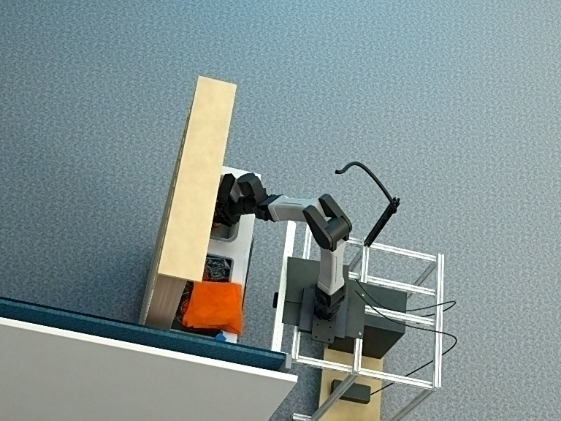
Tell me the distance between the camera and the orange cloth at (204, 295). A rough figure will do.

2.7 meters.

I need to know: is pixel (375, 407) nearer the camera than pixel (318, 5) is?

Yes.

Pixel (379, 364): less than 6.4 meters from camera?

Yes.

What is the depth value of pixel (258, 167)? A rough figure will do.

3.7 meters.

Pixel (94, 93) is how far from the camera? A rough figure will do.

3.7 meters.

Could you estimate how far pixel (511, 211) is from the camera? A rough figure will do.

3.9 meters.

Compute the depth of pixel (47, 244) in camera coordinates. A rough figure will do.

3.3 meters.

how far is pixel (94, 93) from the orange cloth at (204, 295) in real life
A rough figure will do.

1.4 meters.

